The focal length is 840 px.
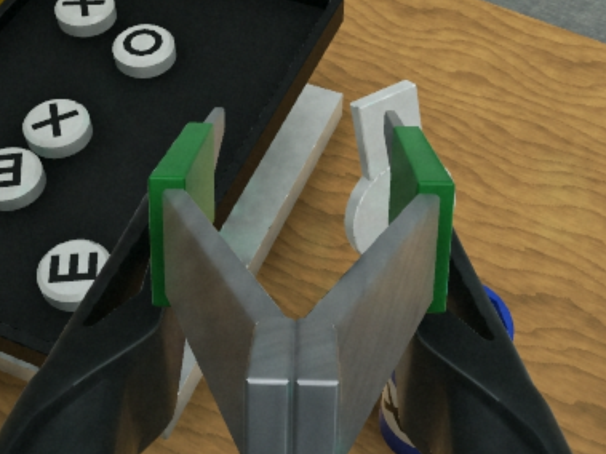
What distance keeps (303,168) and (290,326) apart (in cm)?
23.4

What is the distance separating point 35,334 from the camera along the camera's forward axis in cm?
17.3

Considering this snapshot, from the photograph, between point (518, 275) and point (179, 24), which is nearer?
point (179, 24)

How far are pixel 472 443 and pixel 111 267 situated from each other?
0.129 feet

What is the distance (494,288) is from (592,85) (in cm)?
9.9

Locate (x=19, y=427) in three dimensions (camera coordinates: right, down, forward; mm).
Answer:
(-23, 16, 67)

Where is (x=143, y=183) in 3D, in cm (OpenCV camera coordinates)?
(-3.8, -1.0, 19.7)

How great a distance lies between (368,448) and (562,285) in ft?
0.265

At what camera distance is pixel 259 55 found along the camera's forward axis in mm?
223

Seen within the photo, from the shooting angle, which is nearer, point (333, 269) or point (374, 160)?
point (374, 160)

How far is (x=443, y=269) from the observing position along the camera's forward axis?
6.7cm

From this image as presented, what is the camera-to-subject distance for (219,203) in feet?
0.619

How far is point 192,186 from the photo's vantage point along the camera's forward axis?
0.232 ft

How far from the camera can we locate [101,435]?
70 mm

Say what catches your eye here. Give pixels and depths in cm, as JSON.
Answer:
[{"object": "tweezers", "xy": [317, 411], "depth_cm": 3.4}]

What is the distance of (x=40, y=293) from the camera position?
0.587 ft

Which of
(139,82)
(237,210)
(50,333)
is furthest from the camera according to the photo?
(237,210)

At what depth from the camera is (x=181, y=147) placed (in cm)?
7.7
